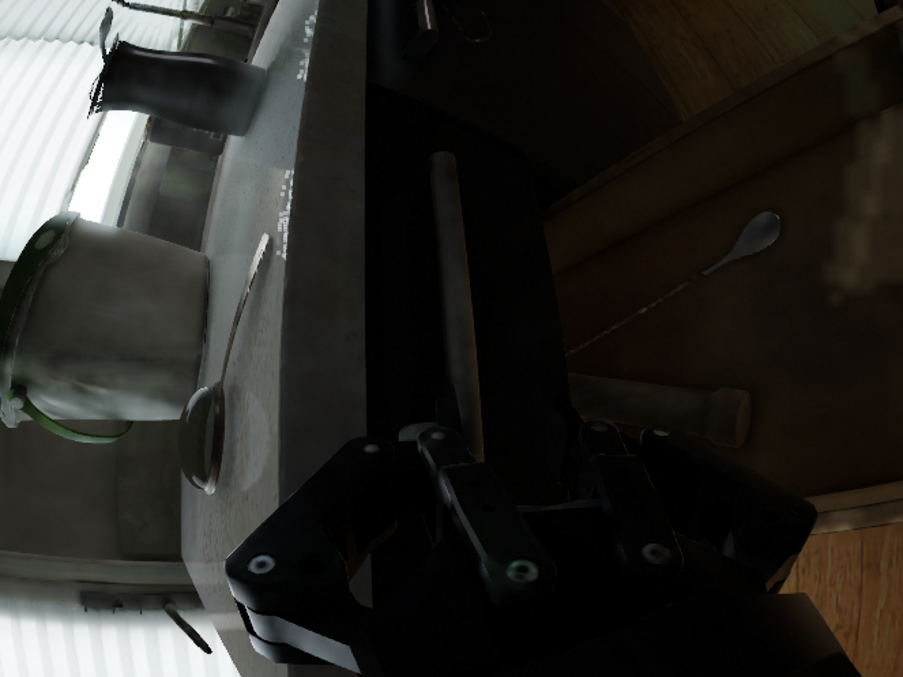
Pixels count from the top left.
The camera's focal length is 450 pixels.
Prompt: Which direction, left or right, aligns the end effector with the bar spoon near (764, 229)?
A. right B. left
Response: A.

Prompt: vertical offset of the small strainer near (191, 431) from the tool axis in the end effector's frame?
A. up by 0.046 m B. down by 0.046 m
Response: B.

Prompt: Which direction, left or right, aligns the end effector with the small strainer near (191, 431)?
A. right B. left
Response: B.

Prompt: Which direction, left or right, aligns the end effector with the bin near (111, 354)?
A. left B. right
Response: A.

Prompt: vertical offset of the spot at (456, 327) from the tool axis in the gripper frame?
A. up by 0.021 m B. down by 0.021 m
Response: A.

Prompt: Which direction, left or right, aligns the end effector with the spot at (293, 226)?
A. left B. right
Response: A.

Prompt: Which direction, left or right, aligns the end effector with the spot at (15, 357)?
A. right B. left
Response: B.

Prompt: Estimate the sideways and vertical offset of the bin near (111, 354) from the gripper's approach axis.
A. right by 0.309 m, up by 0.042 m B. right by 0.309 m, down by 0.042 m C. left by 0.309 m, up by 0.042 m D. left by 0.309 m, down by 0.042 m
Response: D.

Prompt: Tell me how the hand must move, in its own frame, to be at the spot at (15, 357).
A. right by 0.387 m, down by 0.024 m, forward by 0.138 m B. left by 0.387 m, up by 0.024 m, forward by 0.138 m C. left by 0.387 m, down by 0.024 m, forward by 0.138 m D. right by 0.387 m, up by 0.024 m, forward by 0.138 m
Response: C.

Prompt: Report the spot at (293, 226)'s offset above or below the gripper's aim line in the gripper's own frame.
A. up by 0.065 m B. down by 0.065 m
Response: A.

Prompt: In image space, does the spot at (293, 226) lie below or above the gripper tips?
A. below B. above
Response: B.

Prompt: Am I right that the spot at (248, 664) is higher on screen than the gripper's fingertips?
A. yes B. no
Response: B.

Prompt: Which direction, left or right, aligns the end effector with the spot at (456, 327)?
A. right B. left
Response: B.

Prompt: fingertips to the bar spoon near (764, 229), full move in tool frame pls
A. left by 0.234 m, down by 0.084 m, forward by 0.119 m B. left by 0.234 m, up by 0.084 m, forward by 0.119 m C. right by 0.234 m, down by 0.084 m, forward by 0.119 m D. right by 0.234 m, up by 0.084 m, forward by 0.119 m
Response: D.

